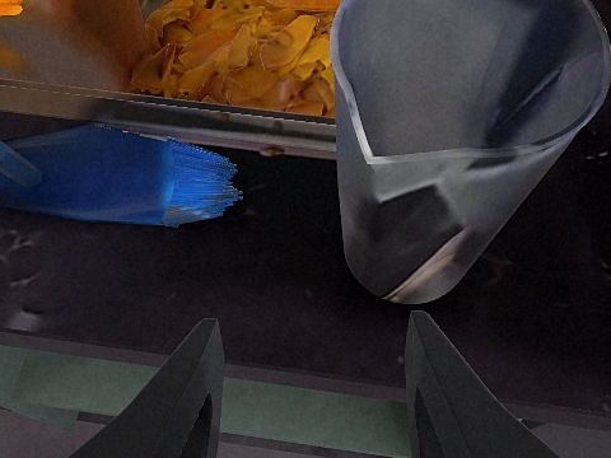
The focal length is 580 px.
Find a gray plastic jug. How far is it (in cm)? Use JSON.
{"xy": [439, 90], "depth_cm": 26.9}
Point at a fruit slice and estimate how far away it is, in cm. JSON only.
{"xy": [279, 55], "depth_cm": 45.2}
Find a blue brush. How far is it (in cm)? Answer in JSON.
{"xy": [94, 192], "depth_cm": 33.8}
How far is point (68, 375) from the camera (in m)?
0.905
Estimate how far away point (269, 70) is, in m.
0.452
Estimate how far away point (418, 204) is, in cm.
20.5
